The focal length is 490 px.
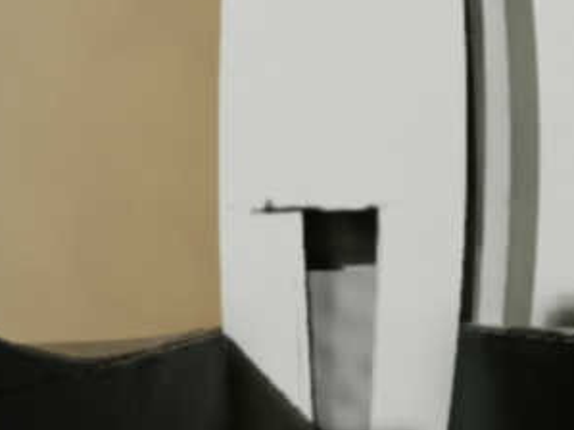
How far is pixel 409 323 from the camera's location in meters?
0.08

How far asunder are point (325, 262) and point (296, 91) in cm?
3.8

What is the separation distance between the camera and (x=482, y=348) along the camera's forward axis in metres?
0.07

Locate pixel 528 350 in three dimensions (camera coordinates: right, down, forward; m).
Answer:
(0.031, 0.018, 0.056)

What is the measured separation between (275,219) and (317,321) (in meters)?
0.02

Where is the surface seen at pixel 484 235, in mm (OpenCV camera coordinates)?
(48, 6, 114)

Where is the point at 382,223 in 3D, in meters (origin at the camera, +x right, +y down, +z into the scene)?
(0.016, 0.002, 0.082)

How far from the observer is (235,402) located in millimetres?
88

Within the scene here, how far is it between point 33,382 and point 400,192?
0.214 ft

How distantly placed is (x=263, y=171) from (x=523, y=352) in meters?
0.05

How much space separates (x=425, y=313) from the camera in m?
0.08

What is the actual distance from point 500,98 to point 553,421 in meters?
0.08

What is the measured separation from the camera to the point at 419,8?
0.08 meters

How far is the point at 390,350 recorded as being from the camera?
85 millimetres

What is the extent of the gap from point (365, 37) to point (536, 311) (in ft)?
0.22

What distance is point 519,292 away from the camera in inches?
4.12

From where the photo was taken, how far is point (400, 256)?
0.270ft

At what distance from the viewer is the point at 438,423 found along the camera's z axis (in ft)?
0.28
